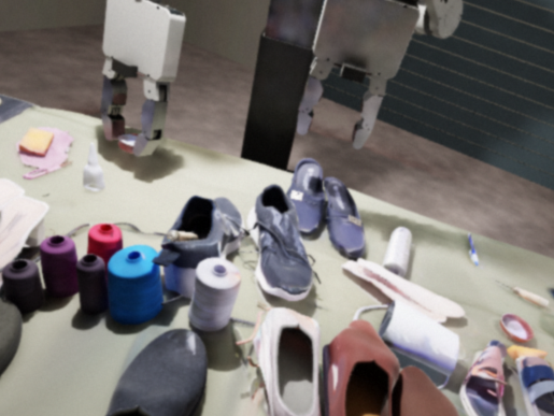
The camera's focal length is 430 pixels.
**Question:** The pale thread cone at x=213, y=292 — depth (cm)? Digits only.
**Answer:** 55.7

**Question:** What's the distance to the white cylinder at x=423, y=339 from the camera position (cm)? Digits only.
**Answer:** 63.0

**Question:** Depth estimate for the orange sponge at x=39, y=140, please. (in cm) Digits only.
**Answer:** 94.9

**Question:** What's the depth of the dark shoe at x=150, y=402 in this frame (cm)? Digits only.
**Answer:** 44.9

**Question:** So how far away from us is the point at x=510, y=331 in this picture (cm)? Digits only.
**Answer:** 76.2

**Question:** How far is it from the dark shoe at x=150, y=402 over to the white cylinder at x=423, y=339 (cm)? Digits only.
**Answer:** 40.0

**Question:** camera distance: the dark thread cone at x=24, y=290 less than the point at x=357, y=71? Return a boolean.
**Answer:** true

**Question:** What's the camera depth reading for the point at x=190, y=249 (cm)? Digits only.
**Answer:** 64.1

